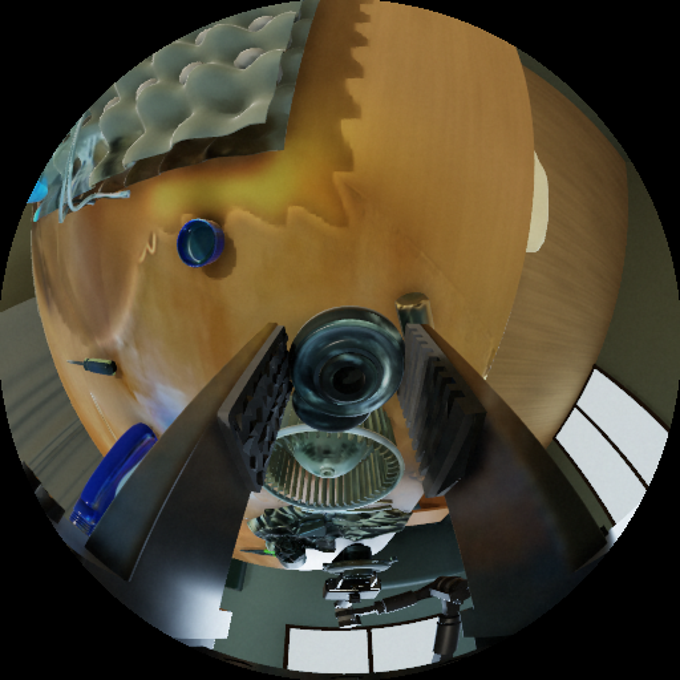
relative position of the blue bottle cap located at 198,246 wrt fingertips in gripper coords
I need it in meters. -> 0.123 left, 0.040 up, 0.117 forward
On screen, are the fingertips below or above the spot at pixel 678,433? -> above
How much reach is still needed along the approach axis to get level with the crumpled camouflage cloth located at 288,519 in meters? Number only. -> 0.114
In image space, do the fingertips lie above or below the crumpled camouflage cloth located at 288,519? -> above
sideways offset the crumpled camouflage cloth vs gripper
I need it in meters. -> 0.098 left
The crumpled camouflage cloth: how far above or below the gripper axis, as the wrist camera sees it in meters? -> 0.403 down
